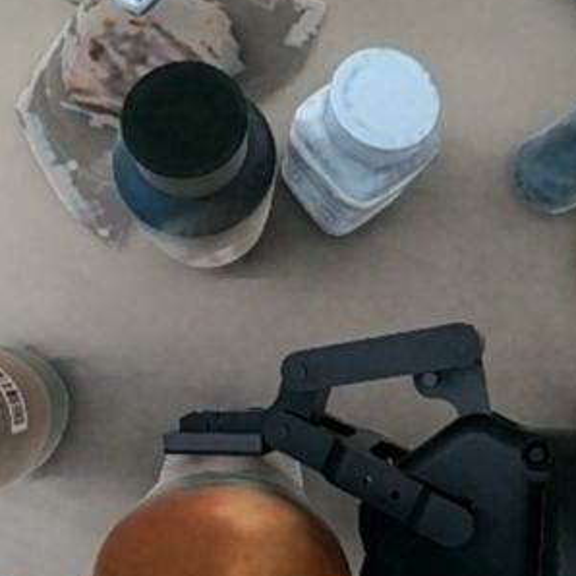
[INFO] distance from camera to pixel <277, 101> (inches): 12.7
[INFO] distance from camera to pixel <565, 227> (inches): 12.9
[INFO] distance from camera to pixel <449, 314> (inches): 12.6
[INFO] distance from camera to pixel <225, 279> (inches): 12.4
